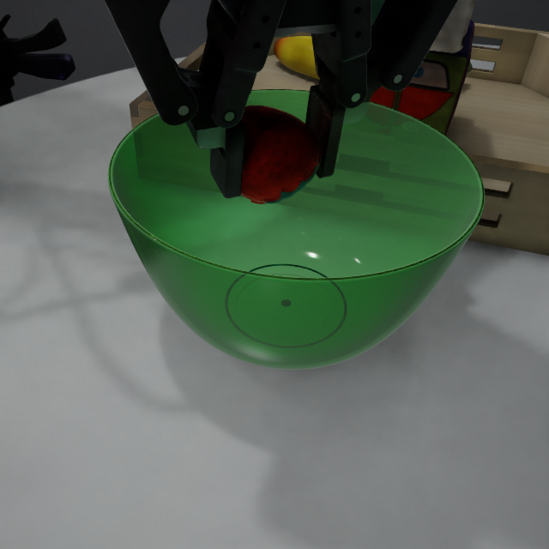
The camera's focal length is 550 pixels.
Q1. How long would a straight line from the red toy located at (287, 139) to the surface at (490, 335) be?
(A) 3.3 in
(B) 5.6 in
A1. (B)

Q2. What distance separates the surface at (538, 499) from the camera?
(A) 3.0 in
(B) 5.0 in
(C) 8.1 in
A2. (C)

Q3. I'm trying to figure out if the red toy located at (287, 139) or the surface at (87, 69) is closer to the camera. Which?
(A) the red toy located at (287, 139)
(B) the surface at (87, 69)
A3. (A)

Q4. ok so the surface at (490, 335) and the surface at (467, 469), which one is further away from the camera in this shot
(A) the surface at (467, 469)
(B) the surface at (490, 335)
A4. (B)

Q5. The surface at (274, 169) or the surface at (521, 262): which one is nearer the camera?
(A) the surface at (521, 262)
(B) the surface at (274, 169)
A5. (B)

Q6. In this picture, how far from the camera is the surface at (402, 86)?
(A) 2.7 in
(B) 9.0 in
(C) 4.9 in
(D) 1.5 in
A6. (B)

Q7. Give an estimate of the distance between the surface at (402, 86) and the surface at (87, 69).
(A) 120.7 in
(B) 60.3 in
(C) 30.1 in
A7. (B)

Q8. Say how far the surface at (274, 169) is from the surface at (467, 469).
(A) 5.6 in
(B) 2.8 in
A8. (A)

